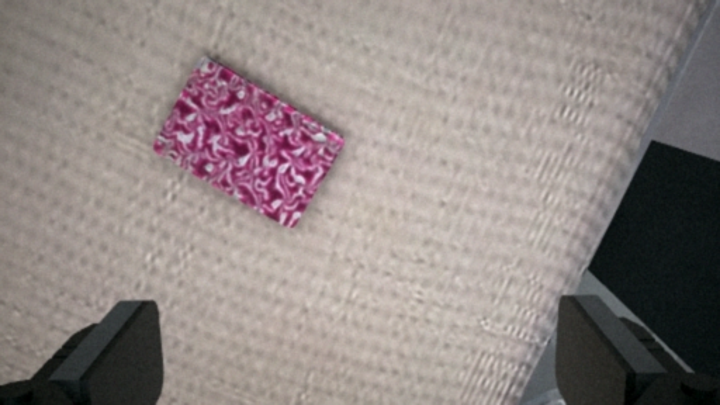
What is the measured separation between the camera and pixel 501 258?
0.387m

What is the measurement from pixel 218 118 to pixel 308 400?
17.4 centimetres

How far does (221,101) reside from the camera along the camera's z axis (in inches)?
14.15

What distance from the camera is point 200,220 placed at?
38.0 centimetres

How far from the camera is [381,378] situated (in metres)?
0.403

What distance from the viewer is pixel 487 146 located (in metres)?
0.373

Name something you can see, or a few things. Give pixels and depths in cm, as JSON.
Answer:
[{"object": "pink patterned cards", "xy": [238, 153], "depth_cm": 36.6}]

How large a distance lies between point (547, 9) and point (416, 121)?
3.52 inches

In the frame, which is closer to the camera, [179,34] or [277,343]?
[179,34]

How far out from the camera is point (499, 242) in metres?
0.385

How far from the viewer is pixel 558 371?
0.145 m

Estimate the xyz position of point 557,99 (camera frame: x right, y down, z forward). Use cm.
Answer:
(10.7, -5.6, 36.7)

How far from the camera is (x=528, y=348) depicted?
1.312ft

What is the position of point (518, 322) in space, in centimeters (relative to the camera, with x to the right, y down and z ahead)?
(9.2, 7.0, 39.6)

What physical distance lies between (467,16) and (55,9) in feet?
0.704

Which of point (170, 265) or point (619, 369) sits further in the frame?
point (170, 265)

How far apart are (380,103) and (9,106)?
0.199 m
